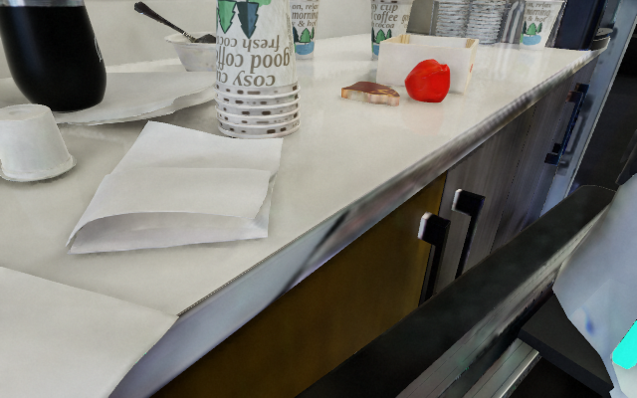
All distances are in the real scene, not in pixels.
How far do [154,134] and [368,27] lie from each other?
1.079 meters

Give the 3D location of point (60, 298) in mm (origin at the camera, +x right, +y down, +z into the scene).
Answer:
(-123, 47, 181)

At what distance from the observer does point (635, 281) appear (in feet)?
0.677

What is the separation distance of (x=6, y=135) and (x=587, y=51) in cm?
124.5

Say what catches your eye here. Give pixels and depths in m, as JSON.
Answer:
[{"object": "white folded paper", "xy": [229, 201], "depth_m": 0.220}, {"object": "red toy tomato", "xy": [420, 81], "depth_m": 0.501}, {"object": "white small pod cup", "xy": [46, 148], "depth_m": 0.283}]

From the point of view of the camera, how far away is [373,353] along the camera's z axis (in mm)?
276

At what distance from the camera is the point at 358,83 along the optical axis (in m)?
0.552

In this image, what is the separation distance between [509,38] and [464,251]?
86.5 cm

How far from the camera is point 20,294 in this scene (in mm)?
183

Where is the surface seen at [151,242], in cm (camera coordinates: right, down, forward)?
(-9.8, 2.5, 22.2)

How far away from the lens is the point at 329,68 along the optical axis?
0.711 meters

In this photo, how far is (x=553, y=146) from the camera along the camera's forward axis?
121.0 centimetres

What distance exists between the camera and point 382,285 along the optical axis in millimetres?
416

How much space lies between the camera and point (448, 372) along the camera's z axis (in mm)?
220

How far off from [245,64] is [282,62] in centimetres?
3.5

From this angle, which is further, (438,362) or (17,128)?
(17,128)

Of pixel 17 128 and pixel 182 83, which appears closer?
pixel 17 128

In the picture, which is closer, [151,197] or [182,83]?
[151,197]
